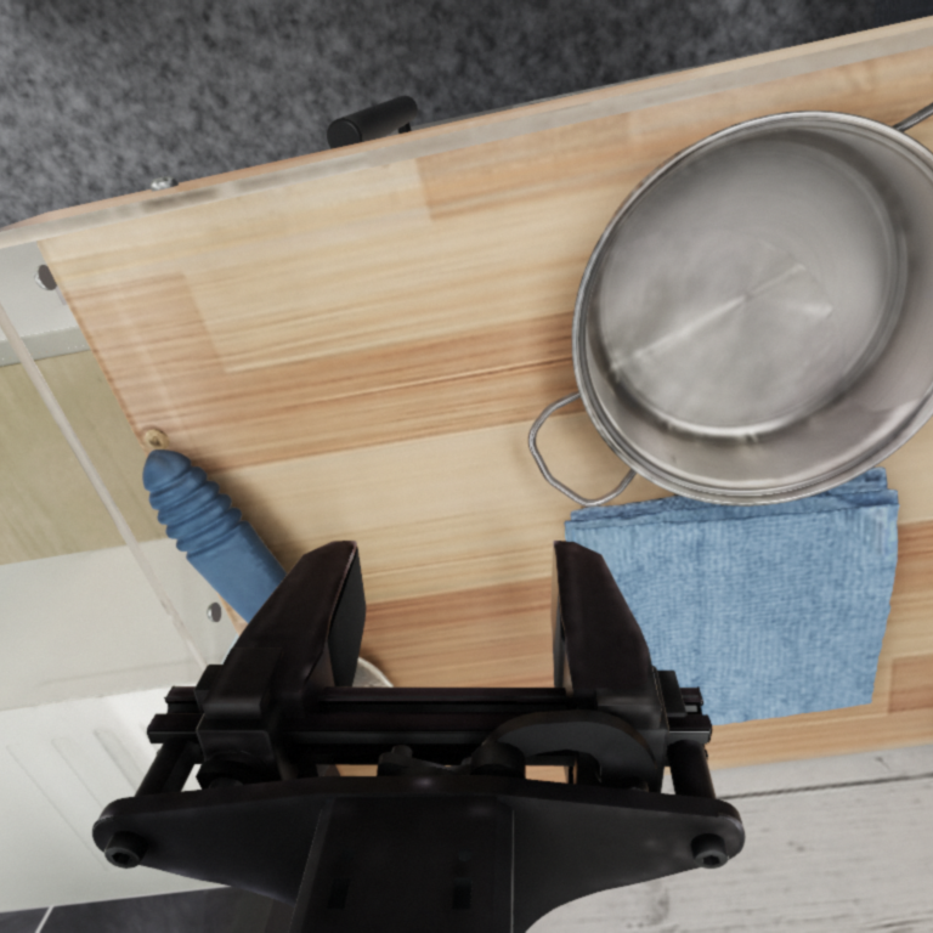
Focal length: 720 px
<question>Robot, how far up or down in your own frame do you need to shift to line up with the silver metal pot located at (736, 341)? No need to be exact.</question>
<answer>Aligning the fingers with the silver metal pot, as seen in the wrist camera, takes a vertical move of 4 cm up.</answer>
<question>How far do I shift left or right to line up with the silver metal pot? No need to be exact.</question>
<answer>Laterally, the silver metal pot lies away from the gripper tips by 8 cm to the right.</answer>
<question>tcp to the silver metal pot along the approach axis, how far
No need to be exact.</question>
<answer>The forward distance from the fingertips along the approach axis to the silver metal pot is 6 cm.</answer>
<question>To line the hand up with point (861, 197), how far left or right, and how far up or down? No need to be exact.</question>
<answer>To center point (861, 197) on the tool axis, the gripper moves 10 cm to the right and 7 cm up.</answer>
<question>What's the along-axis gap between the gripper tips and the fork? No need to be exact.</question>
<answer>The remaining forward travel before the fingers are even with the fork is 5 cm.</answer>
